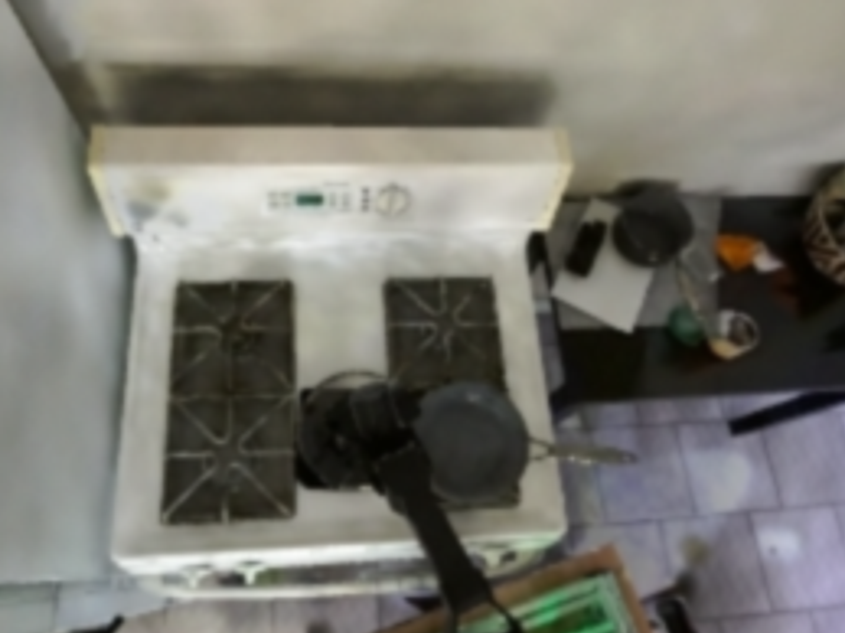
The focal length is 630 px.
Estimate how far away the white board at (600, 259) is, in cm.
154.5
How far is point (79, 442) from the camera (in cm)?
97.6
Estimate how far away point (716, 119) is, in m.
1.30
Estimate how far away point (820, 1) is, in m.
1.03
